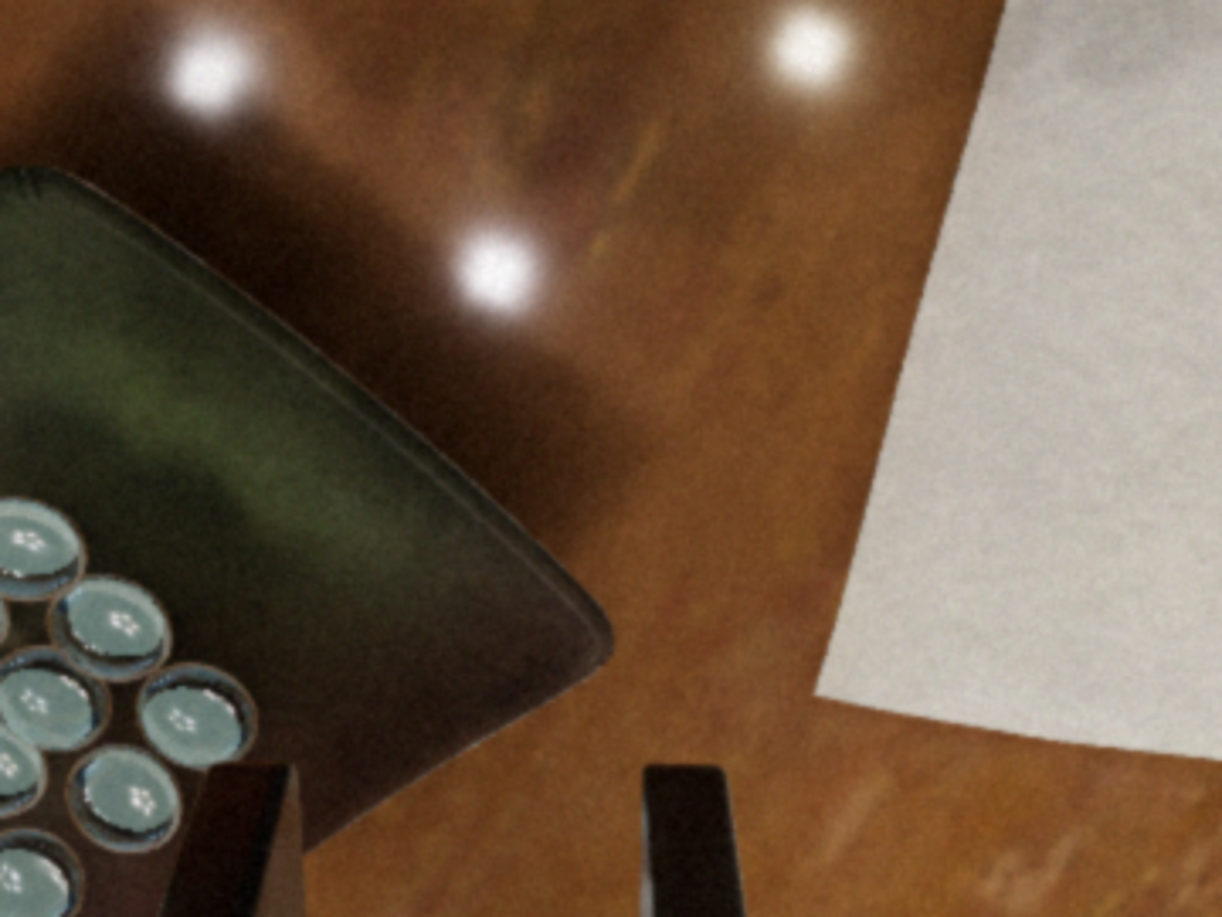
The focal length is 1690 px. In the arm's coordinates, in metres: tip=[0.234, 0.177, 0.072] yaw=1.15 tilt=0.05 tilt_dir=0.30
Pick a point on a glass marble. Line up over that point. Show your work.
Glass marble: at (15, 538)
Where the gripper would land: (484, 321)
Error right in the image: about -0.063 m
Error up in the image: about -0.021 m
Image right, in the arm's axes = (cos(yaw), sin(yaw)) = (cos(1.15), sin(1.15)) = (0.408, 0.913)
Image up, in the arm's axes = (-sin(yaw), cos(yaw)) = (-0.913, 0.408)
Move = error right * image right + error up * image up = -0.063 * (0.408, 0.913) + (-0.021) * (-0.913, 0.408) = (-0.007, -0.066) m
Target = tip + move = (0.234, 0.177) + (-0.007, -0.066) = (0.227, 0.111) m
Length of the move = sqrt((-0.007)^2 + (-0.066)^2) = 0.066 m
Lined up to begin with (within 0.02 m)? 0.066 >= 0.02, so no
